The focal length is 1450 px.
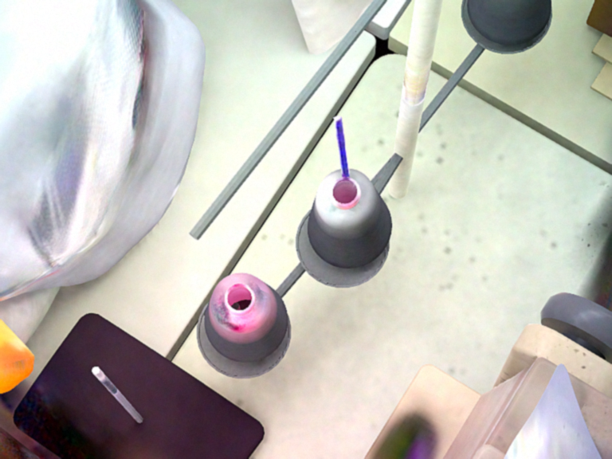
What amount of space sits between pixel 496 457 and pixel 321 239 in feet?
0.990

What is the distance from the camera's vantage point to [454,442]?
1.375 meters

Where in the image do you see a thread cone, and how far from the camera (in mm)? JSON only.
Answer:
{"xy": [264, 319], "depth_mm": 1268}

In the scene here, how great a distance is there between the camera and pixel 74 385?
1456mm

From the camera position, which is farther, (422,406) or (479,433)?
(422,406)

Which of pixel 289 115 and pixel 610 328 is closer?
pixel 289 115

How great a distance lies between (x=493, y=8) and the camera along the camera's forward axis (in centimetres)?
138.4

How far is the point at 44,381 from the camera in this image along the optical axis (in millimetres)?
1455

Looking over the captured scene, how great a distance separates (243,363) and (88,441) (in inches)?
7.29

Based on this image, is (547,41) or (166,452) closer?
(166,452)

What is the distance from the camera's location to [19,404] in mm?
1451

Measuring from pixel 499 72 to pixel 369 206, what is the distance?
41.1 centimetres

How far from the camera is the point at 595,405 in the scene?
3.781ft

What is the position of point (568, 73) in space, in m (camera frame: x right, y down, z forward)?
(0.295, -0.175, 1.625)

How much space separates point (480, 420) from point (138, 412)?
0.362 meters

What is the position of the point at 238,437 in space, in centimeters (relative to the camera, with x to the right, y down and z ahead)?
(-6.9, 21.5, 148.9)

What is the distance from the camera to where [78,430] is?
4.744ft

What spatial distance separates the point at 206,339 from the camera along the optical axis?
4.588ft
